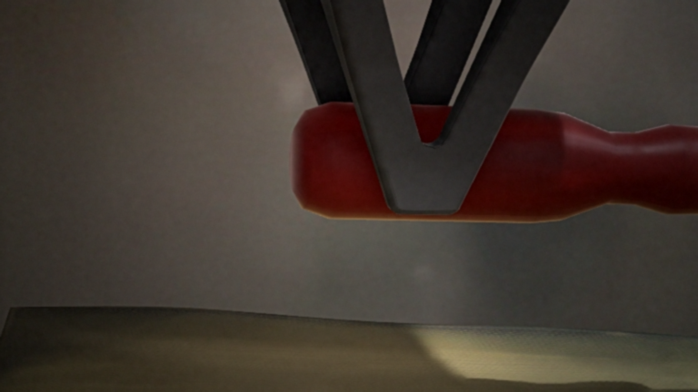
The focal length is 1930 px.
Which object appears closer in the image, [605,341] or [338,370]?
[338,370]

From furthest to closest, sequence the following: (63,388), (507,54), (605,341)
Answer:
(605,341) > (63,388) > (507,54)

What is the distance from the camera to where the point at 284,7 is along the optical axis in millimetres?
422

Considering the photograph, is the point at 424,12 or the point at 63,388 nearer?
the point at 63,388

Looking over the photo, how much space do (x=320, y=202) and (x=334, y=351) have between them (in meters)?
0.090

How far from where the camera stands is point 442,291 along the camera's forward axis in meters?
0.976

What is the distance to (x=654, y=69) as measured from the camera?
0.965m

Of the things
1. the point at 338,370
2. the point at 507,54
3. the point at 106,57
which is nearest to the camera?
the point at 507,54

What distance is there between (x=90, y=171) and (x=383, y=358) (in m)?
0.496

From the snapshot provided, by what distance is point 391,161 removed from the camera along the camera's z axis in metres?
0.394

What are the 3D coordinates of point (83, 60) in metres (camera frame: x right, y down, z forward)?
(-0.130, -0.066, 0.942)

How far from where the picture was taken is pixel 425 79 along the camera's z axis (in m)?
0.425

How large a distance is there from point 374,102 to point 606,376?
0.119 m

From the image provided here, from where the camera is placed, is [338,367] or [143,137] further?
[143,137]

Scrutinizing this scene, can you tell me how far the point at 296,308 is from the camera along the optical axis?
0.972 m

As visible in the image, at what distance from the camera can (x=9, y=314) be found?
502mm

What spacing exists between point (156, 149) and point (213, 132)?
0.095 feet

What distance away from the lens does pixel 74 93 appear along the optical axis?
94.5 cm

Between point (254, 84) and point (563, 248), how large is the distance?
17.7 cm

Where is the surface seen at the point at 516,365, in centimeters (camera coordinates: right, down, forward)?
(4.2, 4.2, 47.9)

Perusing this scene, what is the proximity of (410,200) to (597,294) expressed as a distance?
0.598 meters

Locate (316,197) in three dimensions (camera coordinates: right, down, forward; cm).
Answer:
(-0.7, 0.0, 40.1)

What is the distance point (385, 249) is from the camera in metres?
0.970
